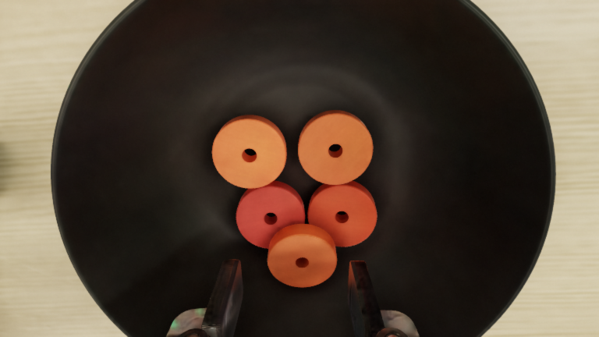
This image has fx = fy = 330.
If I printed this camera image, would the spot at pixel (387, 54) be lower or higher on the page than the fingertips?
higher

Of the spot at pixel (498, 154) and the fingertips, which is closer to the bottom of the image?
the fingertips

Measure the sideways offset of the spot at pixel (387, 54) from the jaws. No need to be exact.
4 cm to the right

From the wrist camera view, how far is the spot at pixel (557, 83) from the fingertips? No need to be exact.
16 cm

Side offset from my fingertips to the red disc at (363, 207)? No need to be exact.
3 cm to the right

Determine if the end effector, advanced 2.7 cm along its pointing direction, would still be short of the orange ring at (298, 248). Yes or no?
no

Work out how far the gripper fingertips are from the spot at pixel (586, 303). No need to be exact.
19 cm

